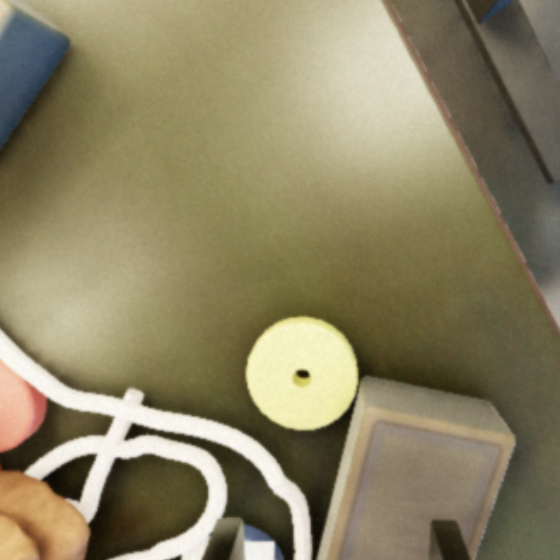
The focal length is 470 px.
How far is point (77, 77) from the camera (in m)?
0.144
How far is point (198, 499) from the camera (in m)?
0.183
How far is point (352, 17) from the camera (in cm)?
14.0
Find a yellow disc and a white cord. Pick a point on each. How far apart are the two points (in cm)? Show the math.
Yellow disc: at (313, 350), depth ≈ 15.7 cm
White cord: at (303, 555), depth ≈ 17.7 cm
Gap in the image plane ≈ 7.9 cm
Depth gap = 17.7 − 15.7 = 2.0 cm
Total distance = √(gap in the image plane² + depth gap²) = √(7.9² + 2.0²) = 8.1 cm
